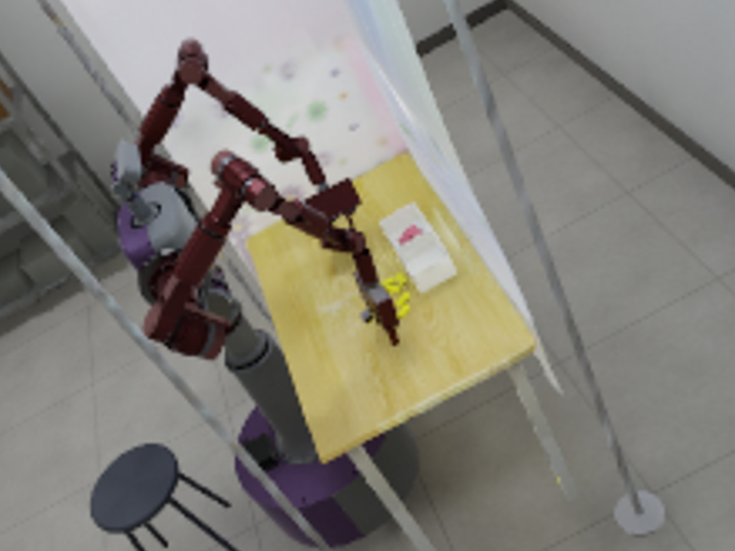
point (421, 314) distance from lens:
2.33 meters
range to point (192, 371):
3.74 meters
lens-to-point (461, 253) distance:
2.43 meters
lens-to-point (458, 297) distance:
2.32 meters
